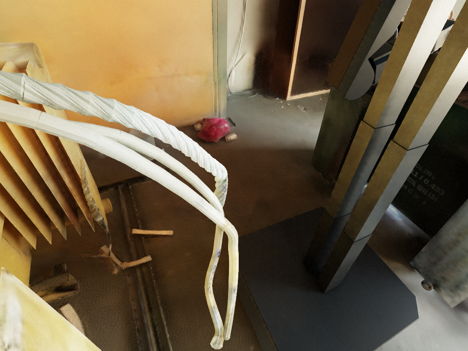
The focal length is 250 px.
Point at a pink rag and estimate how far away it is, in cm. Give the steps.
Location: (209, 131)
Endpoints: (202, 126), (227, 133)
Apparent size = √((227 - 202)² + (133 - 126)²) = 26 px
Physical size ≈ 22.2 cm
Depth = focal length · physical size / apparent size = 250 · 22.2 / 26 = 213.5 cm
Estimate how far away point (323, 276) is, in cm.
97.2
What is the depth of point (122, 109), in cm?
21.2
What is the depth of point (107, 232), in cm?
115.3
